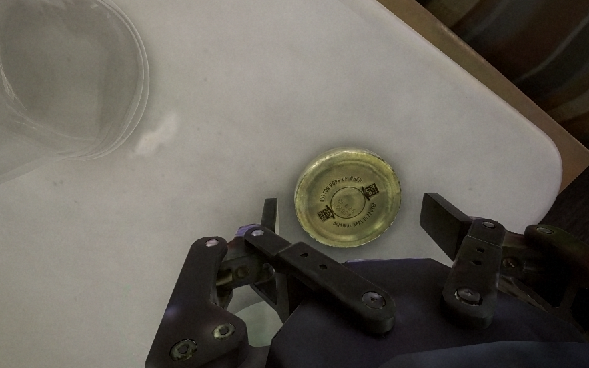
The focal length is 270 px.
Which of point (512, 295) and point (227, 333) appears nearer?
point (227, 333)

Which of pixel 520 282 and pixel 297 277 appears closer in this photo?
pixel 297 277

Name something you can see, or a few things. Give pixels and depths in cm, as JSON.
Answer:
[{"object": "round yellow disc", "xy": [359, 178], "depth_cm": 16.3}]

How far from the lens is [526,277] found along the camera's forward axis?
0.371 feet

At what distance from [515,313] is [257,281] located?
0.287 ft

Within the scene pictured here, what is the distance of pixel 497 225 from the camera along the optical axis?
116 millimetres

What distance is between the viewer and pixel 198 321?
73 millimetres

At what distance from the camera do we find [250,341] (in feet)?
0.459

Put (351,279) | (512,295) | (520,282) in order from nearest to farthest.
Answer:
(351,279) → (520,282) → (512,295)

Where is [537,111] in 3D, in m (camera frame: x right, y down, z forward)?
(0.173, -0.051, 0.198)

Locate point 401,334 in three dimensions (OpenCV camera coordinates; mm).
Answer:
(28, 39, 70)

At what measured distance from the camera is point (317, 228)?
0.174 m

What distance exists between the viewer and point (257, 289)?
0.116 metres

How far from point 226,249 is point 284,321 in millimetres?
36

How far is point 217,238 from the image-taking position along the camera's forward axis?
11.2 centimetres

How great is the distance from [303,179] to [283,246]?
6.3cm

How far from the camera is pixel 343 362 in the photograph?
0.209 feet

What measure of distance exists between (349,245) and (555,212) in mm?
1181
